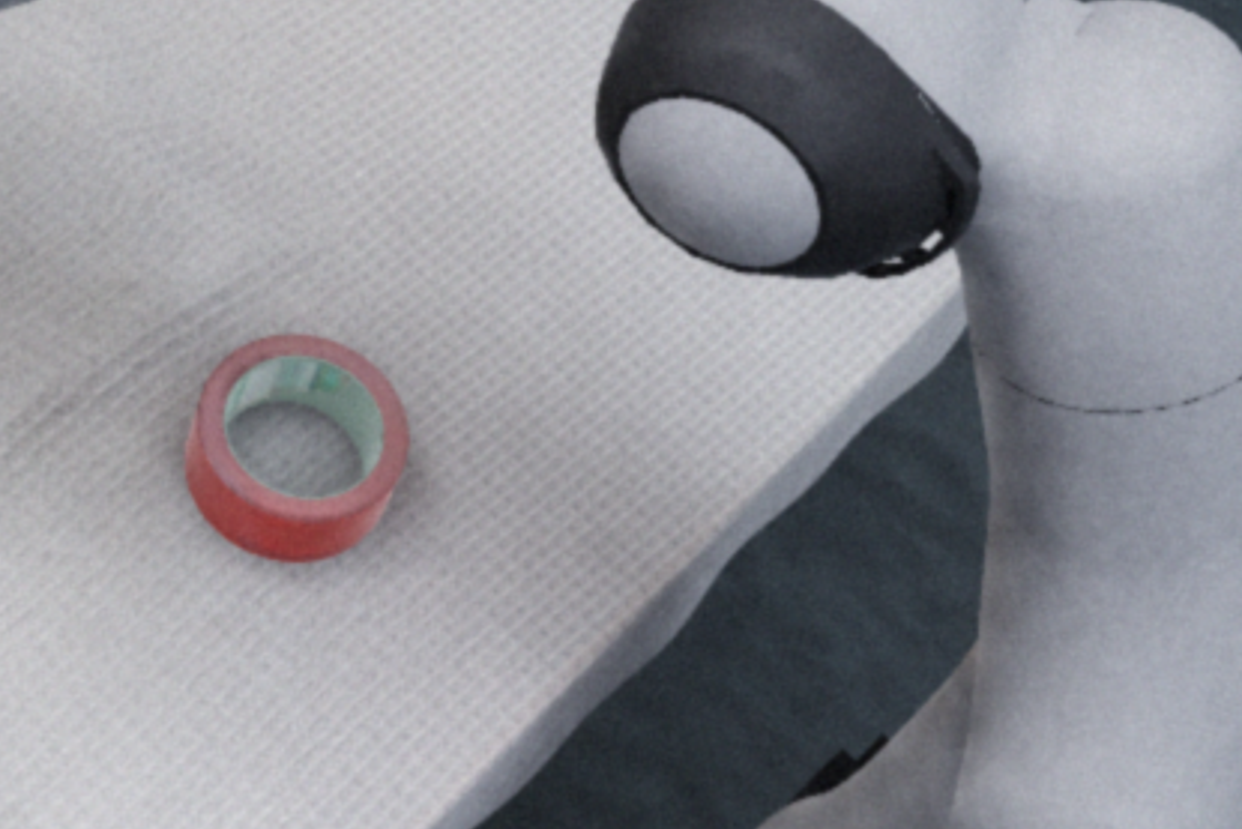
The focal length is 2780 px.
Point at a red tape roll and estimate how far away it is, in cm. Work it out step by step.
Location: (375, 438)
Edge pixels: (260, 556), (332, 341)
Apparent size = √((332 − 260)² + (556 − 341)²) = 227 px
Physical size ≈ 11.4 cm
Distance from the camera = focal length × physical size ÷ apparent size = 2780 × 11.4 ÷ 227 = 139.6 cm
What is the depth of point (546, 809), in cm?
215.4
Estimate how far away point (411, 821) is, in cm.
132.9
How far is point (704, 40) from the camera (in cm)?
81.1
